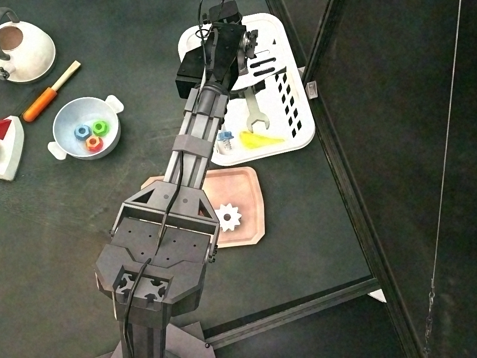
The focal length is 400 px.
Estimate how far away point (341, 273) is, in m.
0.766
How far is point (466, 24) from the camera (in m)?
0.374
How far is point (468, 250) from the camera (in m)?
0.480
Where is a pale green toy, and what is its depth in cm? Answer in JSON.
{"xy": [253, 110], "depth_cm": 75.8}
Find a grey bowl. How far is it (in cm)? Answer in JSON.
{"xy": [66, 136], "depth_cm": 78.4}
